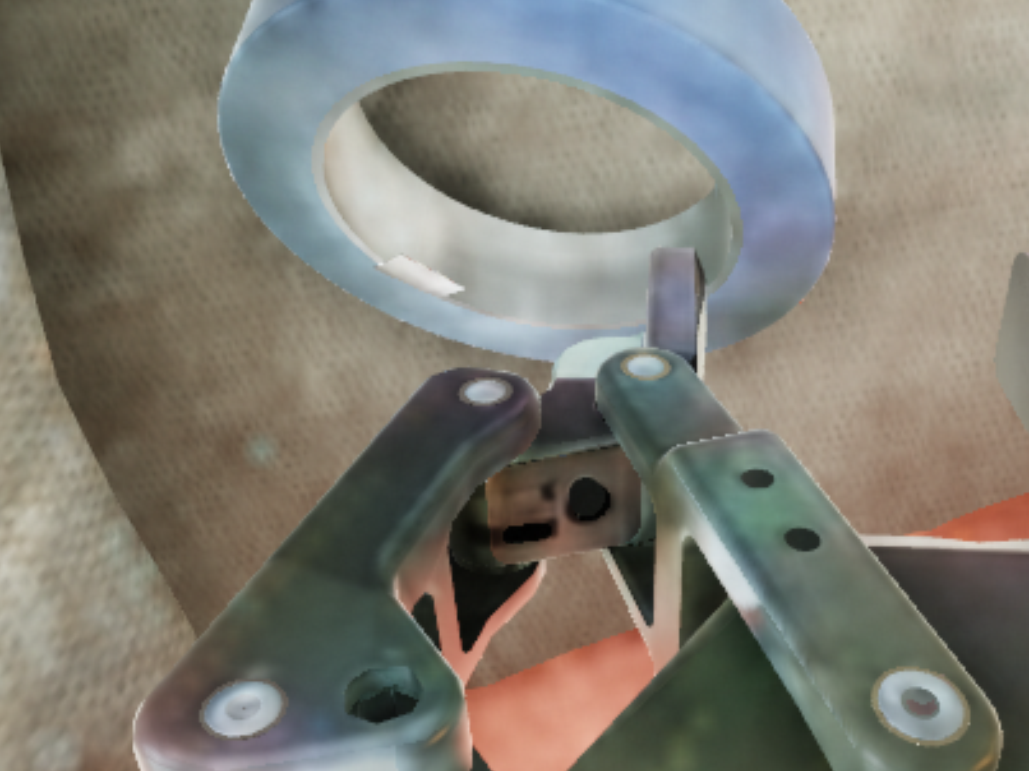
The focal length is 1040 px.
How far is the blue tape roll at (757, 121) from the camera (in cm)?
16.1
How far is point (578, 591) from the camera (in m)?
0.272
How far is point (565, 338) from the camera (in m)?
0.225
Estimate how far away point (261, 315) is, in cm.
24.3
